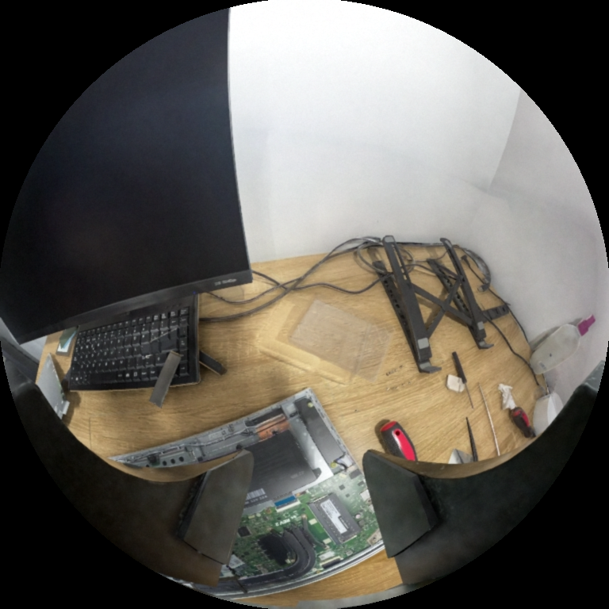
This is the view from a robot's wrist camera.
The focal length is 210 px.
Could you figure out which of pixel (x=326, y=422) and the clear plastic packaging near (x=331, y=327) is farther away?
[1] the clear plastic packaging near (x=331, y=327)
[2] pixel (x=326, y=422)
1
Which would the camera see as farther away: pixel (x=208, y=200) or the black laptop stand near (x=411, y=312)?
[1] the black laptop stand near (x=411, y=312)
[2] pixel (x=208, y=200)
1
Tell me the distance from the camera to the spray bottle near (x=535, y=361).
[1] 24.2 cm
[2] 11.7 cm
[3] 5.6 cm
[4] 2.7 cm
1
